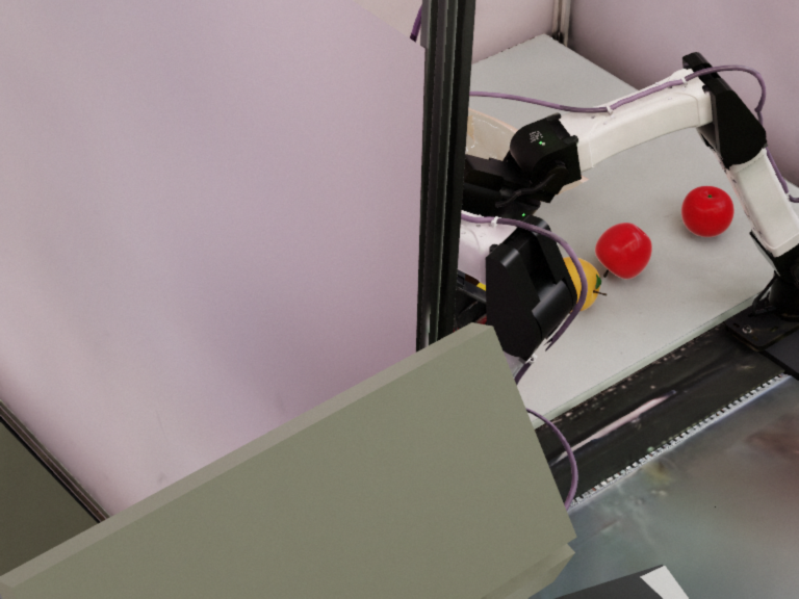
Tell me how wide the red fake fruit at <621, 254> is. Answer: 0.08m
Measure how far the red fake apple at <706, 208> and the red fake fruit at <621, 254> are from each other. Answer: 0.17m
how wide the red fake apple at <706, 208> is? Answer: 0.08m
